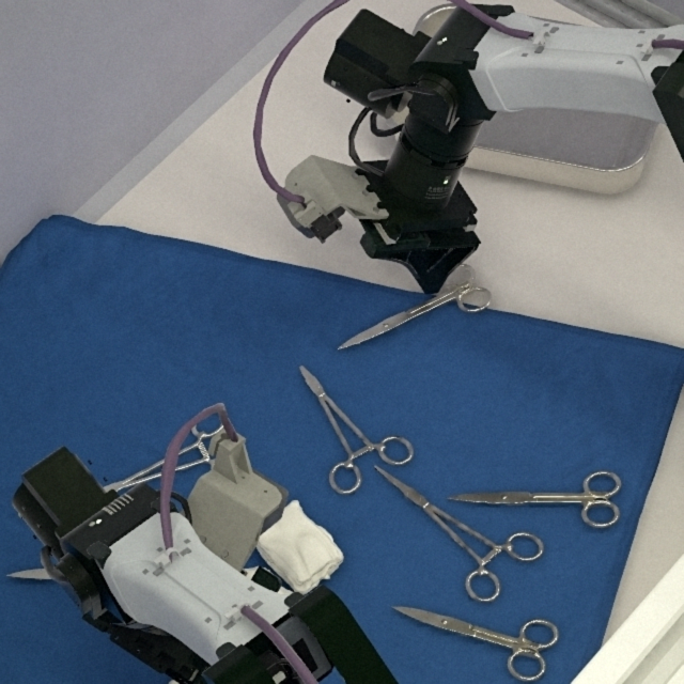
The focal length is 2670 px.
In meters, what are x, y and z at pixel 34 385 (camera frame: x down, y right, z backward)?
(0.037, -0.260, -2.259)

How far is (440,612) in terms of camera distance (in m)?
2.084

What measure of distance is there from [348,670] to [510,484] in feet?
1.952

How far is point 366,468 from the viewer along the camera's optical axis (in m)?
2.172

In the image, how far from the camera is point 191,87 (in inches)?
95.78

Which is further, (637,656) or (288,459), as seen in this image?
(288,459)

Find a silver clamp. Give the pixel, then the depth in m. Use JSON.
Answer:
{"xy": [321, 393], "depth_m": 2.214}

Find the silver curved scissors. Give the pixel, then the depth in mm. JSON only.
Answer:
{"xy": [440, 620], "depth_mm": 2071}

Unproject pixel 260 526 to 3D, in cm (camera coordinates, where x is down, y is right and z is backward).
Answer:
(13.1, -5.8, -189.4)

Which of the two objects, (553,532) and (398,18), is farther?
(398,18)

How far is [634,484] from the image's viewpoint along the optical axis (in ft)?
6.991

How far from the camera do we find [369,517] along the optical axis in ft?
7.031

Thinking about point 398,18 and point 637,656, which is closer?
point 637,656

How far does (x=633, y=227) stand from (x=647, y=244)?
0.022m

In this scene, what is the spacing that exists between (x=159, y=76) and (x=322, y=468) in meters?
0.425

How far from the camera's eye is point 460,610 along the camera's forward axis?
2.083 metres

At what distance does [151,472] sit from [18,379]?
157 millimetres

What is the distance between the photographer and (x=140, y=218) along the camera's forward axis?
7.737 ft

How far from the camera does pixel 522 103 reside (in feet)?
6.524
